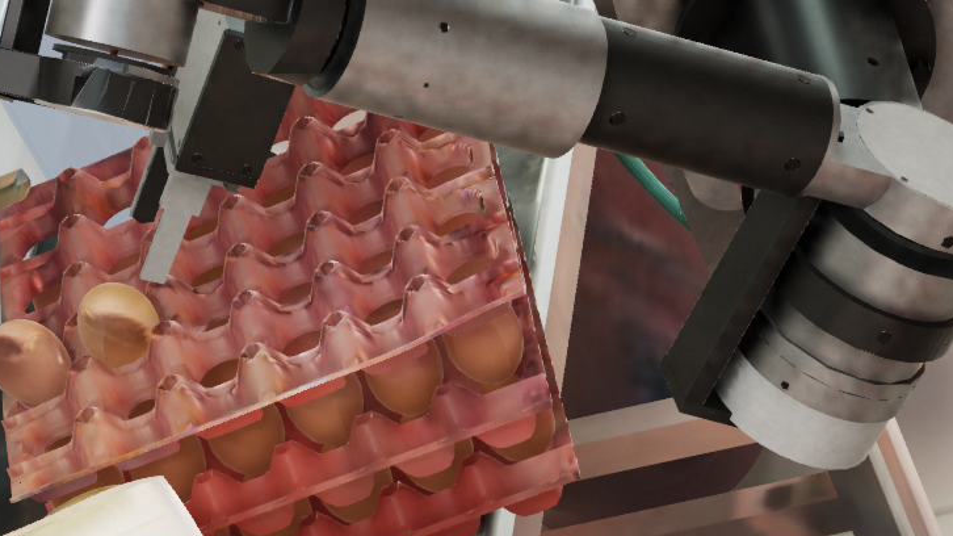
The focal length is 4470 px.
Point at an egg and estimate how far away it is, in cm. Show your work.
Pixel: (117, 310)
Edges: (101, 361), (129, 286)
Apparent span = √((129 − 101)² + (361 − 286)²) = 80 px
Physical span ≈ 4.3 cm
Distance = focal length × physical span / apparent span = 4470 × 4.3 / 80 = 240.3 cm
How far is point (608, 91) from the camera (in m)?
1.90
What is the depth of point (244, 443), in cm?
238.0
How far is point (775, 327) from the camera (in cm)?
200.7
